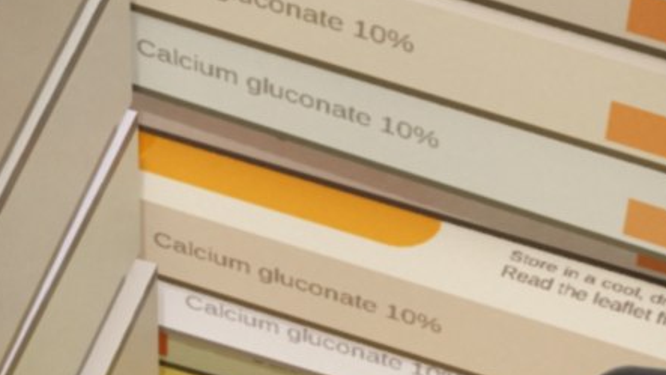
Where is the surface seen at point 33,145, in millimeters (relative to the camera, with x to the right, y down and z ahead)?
(-34, -5, 294)

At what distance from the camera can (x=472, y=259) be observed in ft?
1.182

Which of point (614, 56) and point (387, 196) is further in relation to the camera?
point (387, 196)

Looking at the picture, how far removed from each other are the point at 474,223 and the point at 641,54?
5.4 cm

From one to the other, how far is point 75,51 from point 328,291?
0.075 m

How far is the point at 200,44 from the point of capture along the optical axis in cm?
34.4

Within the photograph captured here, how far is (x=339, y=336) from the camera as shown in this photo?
0.371m

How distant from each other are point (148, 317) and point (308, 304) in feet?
0.086

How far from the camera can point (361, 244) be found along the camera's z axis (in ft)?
1.186

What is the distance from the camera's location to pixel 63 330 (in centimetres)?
32.4

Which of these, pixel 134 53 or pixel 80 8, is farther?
pixel 134 53

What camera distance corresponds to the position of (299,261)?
0.362 m

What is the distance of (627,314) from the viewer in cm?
35.4

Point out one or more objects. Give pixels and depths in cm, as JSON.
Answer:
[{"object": "stacked box", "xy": [122, 363], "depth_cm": 34.6}]

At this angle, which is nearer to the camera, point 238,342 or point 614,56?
point 614,56

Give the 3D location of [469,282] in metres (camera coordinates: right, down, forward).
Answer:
(0.019, 0.013, 0.357)

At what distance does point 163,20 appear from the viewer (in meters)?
0.341

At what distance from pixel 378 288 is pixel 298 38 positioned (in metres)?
0.044
